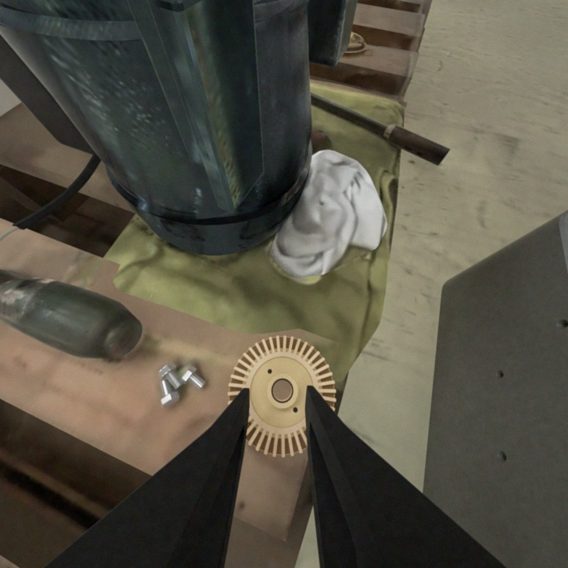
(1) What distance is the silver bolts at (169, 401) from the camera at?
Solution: About 113 millimeters from the camera.
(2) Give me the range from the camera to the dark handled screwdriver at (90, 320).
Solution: 106 millimeters.
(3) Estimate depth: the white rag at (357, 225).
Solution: Somewhere near 139 millimeters.
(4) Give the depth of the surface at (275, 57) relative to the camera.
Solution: It's 76 millimeters away.
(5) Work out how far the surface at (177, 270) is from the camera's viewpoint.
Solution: The depth is 153 millimeters.
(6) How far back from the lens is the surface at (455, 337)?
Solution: The camera is 326 millimeters from the surface at (455, 337).
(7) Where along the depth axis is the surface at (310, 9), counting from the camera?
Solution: Maybe 99 millimeters.
